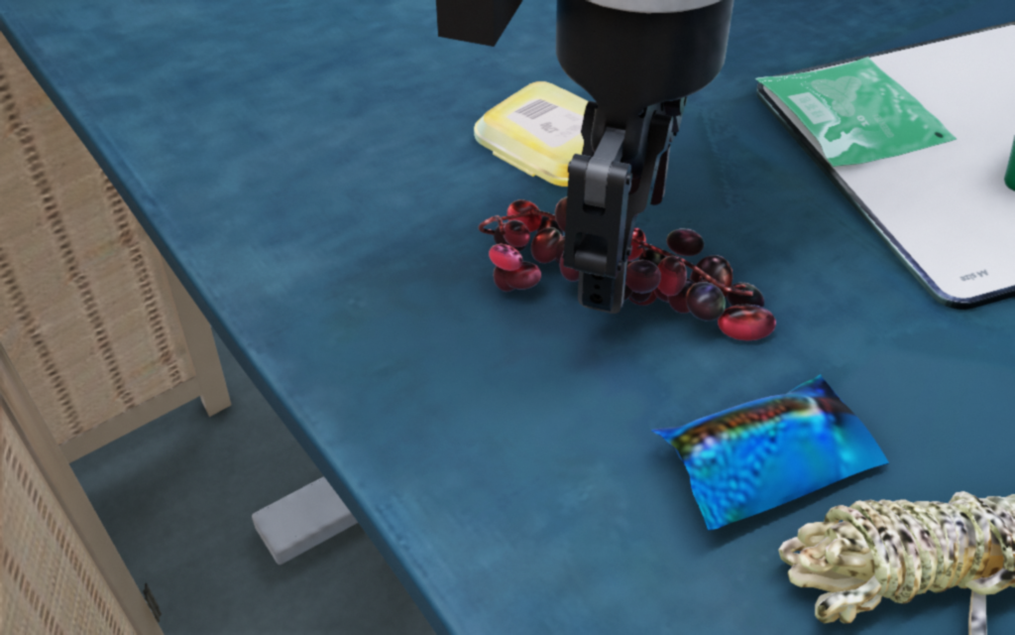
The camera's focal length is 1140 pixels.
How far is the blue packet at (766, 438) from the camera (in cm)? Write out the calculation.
Physical size ≈ 4.8 cm
Opposite edges: (753, 400), (789, 501)
Size in the image = √((789 − 753)² + (501 − 400)²) = 107 px
Depth = focal length × physical size / size in the image = 1140 × 4.8 / 107 = 51.1 cm
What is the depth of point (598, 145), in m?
0.496
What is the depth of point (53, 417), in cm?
138.1
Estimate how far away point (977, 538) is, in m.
0.458
